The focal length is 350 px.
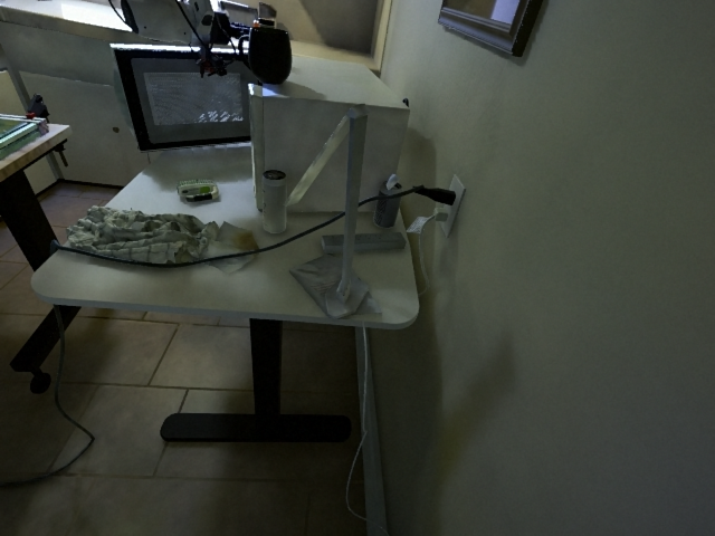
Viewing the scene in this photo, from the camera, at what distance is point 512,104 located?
0.530 metres

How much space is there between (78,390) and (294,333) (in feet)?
2.662

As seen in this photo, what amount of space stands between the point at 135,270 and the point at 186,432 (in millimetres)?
726

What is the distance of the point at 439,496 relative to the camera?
693 millimetres

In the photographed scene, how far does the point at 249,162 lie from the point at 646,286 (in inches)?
45.58

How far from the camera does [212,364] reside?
1.417 metres

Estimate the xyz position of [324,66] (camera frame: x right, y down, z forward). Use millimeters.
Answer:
(-105, -645, 1108)

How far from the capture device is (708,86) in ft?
0.858

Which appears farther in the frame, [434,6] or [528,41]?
[434,6]

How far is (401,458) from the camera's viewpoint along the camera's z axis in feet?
3.154

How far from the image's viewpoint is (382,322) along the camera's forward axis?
0.713 meters

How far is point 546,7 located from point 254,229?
72.4 centimetres

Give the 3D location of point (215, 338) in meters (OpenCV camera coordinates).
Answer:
(-0.623, 0.310, 1.513)

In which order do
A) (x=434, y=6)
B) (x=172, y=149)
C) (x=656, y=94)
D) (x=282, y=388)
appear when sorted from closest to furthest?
(x=656, y=94)
(x=434, y=6)
(x=172, y=149)
(x=282, y=388)

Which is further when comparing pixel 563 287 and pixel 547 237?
pixel 547 237

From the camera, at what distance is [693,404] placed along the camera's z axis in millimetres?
257

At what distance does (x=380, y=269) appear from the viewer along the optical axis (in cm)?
84.5
